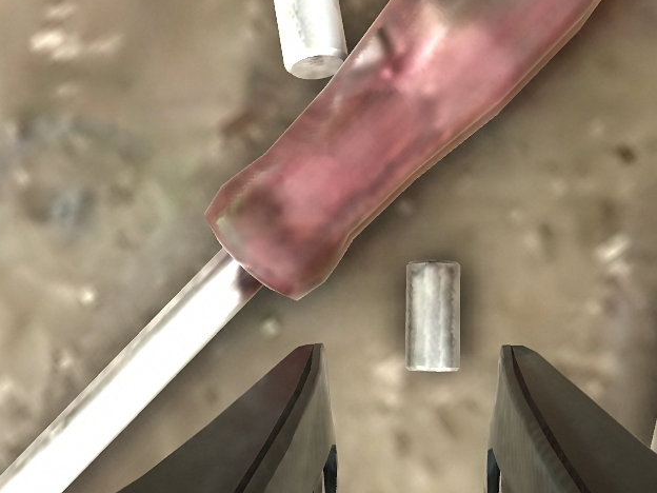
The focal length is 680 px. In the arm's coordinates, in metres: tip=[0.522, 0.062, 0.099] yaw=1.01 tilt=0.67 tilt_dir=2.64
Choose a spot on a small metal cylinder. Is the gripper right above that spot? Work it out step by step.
Small metal cylinder: at (425, 346)
Going straight down, the gripper lands at: (419, 381)
Gap right in the picture: about 0.002 m
Gap up in the picture: about 0.007 m
Picture right, in the arm's axes = (cos(yaw), sin(yaw)) = (cos(1.01), sin(1.01)) = (0.532, 0.847)
Picture up, in the arm's axes = (-sin(yaw), cos(yaw)) = (-0.847, 0.532)
Move = gap right * picture right + gap up * picture up = 0.002 * (0.532, 0.847) + 0.007 * (-0.847, 0.532) = (-0.005, 0.005) m
Target = tip + move = (0.522, 0.062) + (-0.005, 0.005) = (0.517, 0.067) m
Distance to move = sqrt((-0.005)^2 + 0.005^2) = 0.007 m
Lined up (within 0.02 m)? 0.007 < 0.02, so yes
